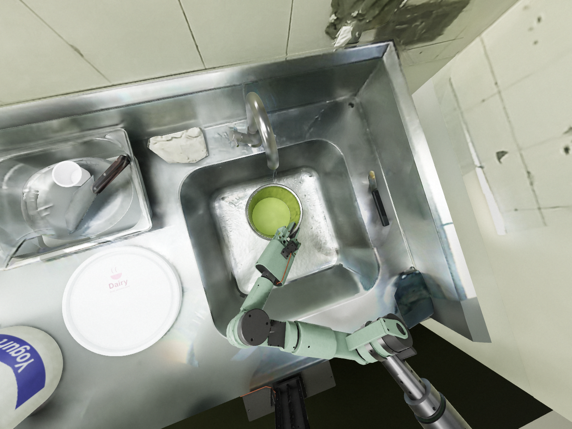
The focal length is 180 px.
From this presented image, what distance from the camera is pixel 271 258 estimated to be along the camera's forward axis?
0.47 meters

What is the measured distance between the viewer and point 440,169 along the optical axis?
792 mm

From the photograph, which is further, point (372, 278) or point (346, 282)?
point (346, 282)

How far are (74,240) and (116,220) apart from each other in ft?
0.36

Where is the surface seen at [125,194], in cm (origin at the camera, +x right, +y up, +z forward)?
(-44.2, 5.6, 48.5)

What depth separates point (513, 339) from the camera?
70.7 centimetres

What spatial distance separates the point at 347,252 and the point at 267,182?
1.488 feet

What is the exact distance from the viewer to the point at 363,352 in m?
0.41

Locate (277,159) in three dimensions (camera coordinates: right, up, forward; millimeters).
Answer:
(-18, 116, 374)

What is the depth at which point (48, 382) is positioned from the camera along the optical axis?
0.41 meters

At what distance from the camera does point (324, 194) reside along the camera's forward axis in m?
0.78

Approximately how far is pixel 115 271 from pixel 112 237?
0.11 meters

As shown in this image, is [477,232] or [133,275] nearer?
[133,275]

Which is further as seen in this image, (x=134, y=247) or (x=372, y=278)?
(x=372, y=278)

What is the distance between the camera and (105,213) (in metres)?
0.48

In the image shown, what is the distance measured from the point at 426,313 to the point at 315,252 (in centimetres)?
41.5

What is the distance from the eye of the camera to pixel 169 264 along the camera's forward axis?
1.567 feet

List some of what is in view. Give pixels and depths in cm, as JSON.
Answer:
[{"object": "knife", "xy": [82, 199], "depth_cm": 45.0}, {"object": "dark cloth", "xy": [406, 299], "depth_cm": 51.9}, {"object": "silver sink tap spout", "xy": [256, 112], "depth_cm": 32.0}, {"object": "round white disc", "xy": [112, 311], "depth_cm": 45.3}, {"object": "small white cup", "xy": [65, 176], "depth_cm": 45.9}]
